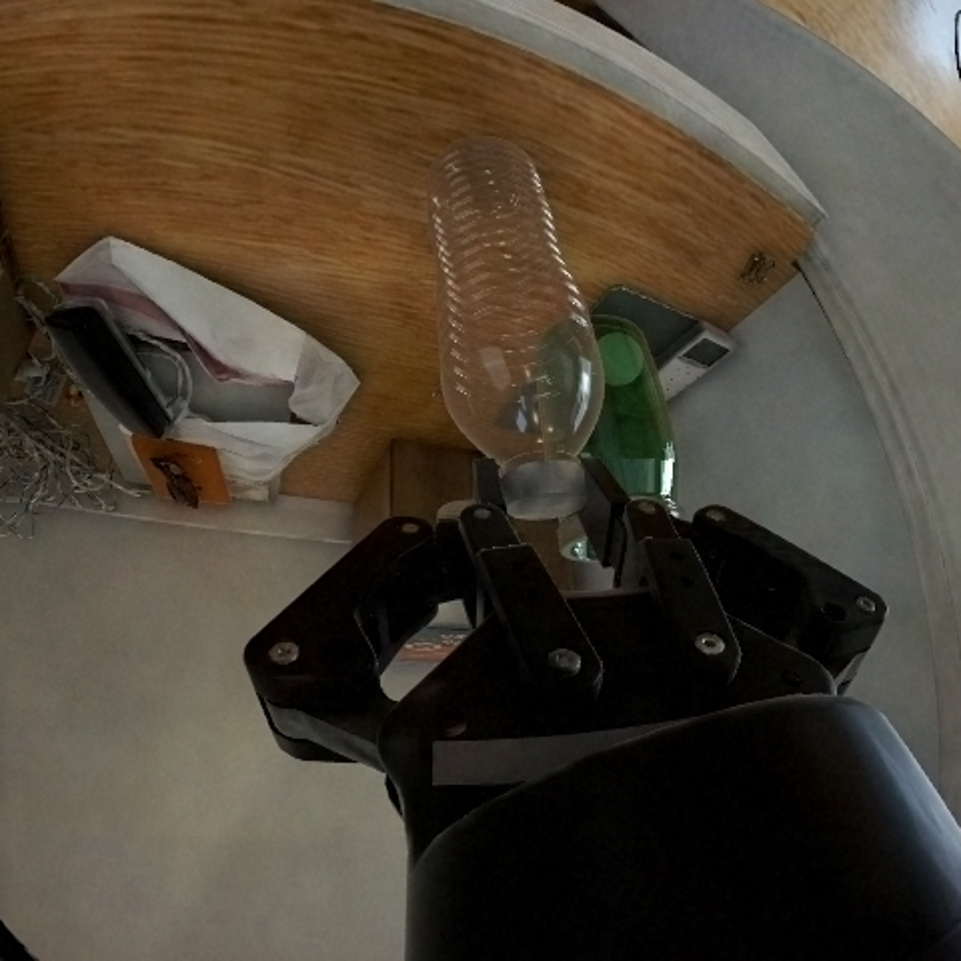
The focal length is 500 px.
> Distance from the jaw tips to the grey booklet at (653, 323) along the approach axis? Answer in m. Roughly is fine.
0.22 meters.
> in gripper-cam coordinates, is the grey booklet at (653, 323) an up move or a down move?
Up.
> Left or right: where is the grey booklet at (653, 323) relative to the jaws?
Right.
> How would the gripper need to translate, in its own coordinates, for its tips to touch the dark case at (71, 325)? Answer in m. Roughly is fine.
Left by 0.30 meters, up by 0.06 meters, forward by 0.14 meters.
